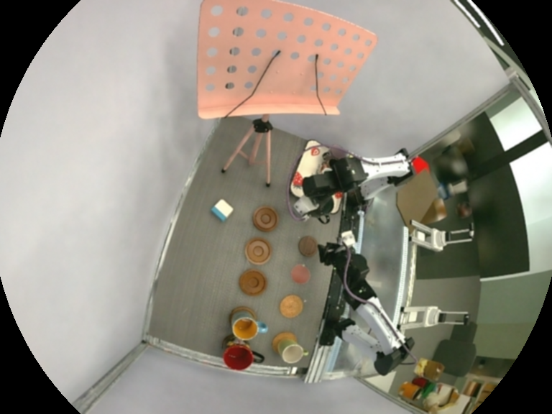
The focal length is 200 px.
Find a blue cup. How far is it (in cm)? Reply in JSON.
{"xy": [241, 329], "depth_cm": 64.0}
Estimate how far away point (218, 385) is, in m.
0.494
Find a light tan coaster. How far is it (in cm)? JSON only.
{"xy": [291, 305], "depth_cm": 73.0}
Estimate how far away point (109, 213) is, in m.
0.307
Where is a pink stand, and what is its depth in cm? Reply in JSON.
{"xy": [293, 83], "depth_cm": 40.5}
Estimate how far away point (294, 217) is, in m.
0.531
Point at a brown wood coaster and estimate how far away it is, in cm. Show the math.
Position in the image: (267, 222)
Edge pixels: (265, 205), (265, 232)
Size in the image = 232 - 205 = 27 px
Actual size ~ 11.1 cm
Distance from the camera = focal length * actual size / size in the image = 200 * 11.1 / 27 = 82.2 cm
